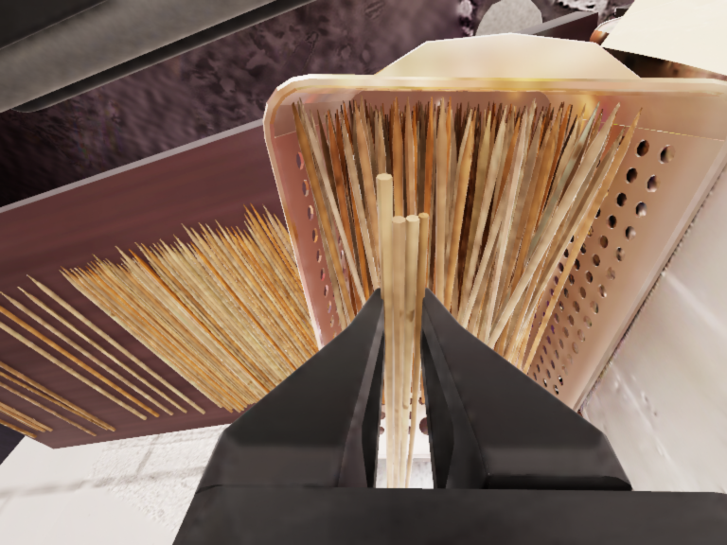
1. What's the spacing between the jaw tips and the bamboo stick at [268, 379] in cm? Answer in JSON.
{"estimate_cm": 30.2}
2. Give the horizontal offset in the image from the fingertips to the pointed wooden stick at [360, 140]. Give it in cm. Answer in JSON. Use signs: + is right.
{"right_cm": -1.6}
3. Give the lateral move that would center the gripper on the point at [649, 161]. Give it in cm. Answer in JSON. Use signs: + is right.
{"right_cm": 9.5}
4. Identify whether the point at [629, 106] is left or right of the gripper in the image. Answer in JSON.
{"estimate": "right"}
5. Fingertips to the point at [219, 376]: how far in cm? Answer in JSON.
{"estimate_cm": 32.7}
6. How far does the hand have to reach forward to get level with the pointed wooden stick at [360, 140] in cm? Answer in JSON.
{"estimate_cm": 3.4}
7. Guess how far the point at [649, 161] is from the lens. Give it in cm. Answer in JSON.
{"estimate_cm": 12.9}
